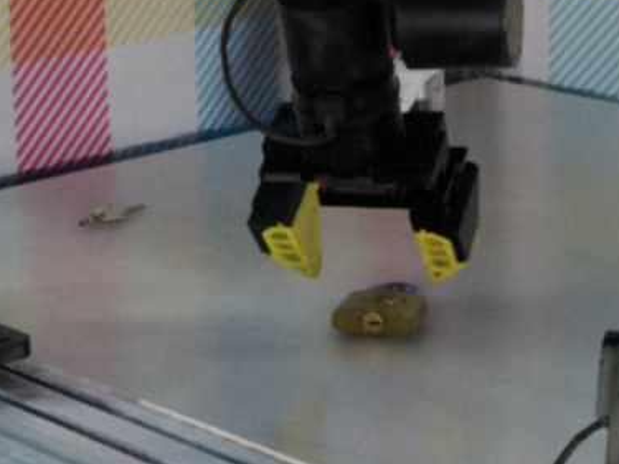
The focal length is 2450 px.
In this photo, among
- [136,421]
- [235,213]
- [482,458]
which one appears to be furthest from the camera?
[235,213]

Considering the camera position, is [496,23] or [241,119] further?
[241,119]

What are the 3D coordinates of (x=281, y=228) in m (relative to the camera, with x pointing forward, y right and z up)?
(1.376, -0.016, 0.002)

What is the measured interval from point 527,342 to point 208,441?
22.9 cm

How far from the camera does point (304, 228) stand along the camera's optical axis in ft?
4.584

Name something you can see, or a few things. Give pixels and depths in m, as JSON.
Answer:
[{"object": "brass padlock", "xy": [359, 319], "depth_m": 1.421}]

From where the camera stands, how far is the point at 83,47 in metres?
1.874

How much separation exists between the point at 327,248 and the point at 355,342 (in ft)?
0.636

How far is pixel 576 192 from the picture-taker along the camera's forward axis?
171.9cm

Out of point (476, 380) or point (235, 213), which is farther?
point (235, 213)

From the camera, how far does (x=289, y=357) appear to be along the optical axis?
4.574ft

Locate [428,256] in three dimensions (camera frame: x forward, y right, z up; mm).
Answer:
(1376, 66, -14)

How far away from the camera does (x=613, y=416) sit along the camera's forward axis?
0.959 metres

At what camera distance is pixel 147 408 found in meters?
1.330

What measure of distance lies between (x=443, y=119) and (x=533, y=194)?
0.366 meters

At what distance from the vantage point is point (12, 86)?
1.838 metres

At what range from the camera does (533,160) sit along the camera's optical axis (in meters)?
1.806

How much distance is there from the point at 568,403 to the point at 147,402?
0.226 m
